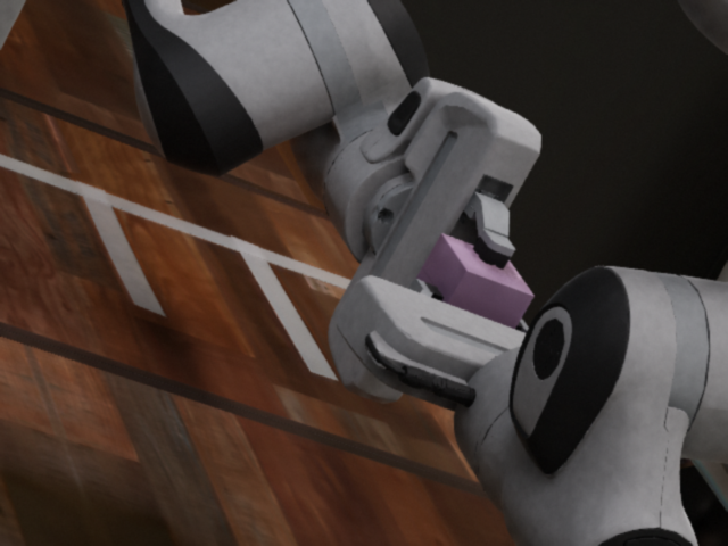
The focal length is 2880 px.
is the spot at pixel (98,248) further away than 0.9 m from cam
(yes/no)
Yes
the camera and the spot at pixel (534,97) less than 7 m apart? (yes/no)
Yes
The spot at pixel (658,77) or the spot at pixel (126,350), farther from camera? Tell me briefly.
It would be the spot at pixel (658,77).
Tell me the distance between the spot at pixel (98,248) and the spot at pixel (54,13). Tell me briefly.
Looks like 0.51 m.
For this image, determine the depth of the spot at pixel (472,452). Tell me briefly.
I'd say 1.59 m.
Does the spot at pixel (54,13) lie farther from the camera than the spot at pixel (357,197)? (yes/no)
Yes
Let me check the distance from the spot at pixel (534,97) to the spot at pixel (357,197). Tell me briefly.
I get 1.79 m.
